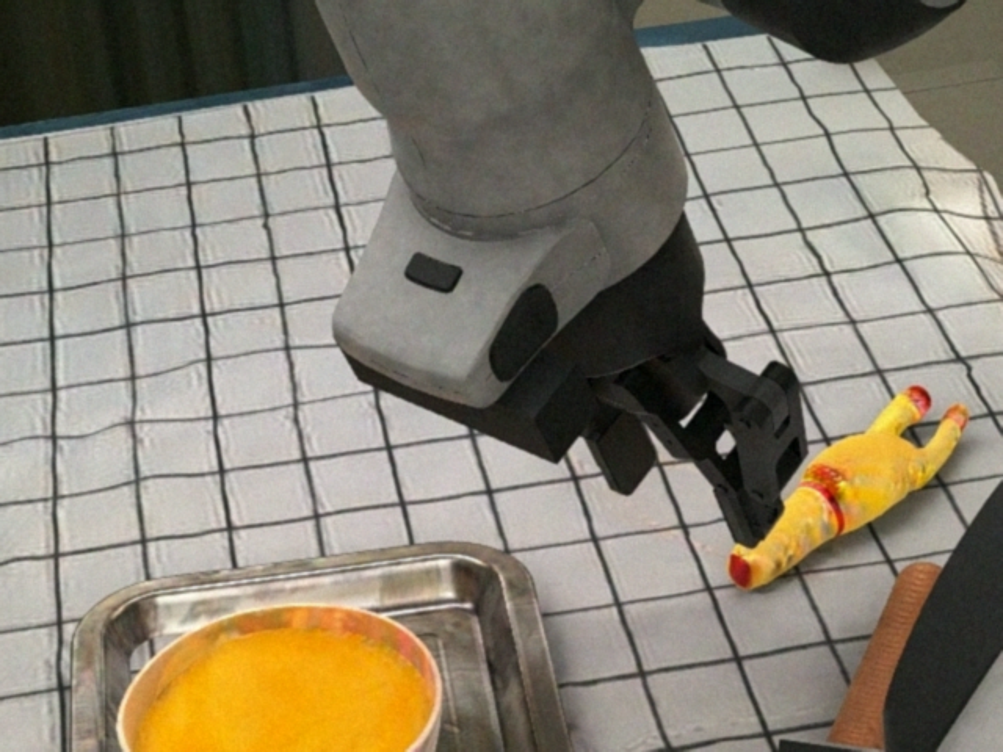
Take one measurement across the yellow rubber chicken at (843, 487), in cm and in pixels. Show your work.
Real size ≈ 3.5 cm
Opposite edges: (819, 454), (869, 521)
Size in the image = √((869 - 819)² + (521 - 454)²) = 84 px
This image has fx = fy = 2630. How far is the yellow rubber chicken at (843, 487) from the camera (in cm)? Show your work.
Distance = focal length · real size / size in the image = 2630 · 3.5 / 84 = 109.6 cm
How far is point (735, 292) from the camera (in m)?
1.28
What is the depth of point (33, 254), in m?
1.36
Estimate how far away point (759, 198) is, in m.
1.36
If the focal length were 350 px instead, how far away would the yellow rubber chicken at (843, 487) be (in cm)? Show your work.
Distance = focal length · real size / size in the image = 350 · 3.5 / 84 = 14.6 cm
